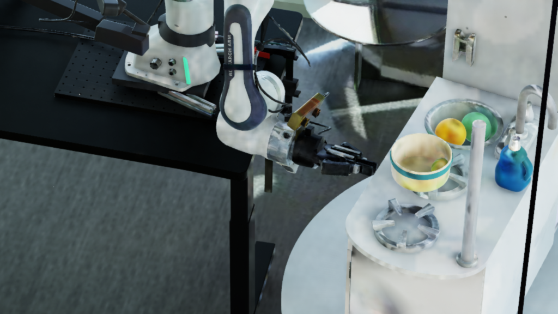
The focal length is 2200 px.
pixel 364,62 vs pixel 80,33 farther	Pixel 364,62
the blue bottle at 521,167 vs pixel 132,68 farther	Pixel 132,68
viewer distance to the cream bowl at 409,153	14.9 feet
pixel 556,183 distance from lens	15.7 feet
